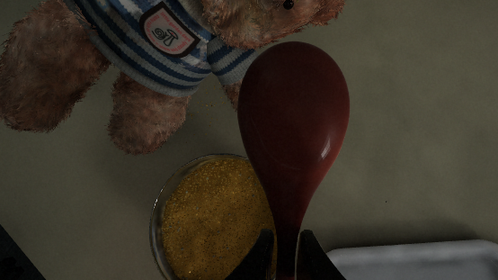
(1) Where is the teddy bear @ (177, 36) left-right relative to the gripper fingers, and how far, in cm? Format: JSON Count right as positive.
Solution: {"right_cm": -7.9}
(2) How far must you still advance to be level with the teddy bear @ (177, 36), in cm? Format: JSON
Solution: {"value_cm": 9.9}
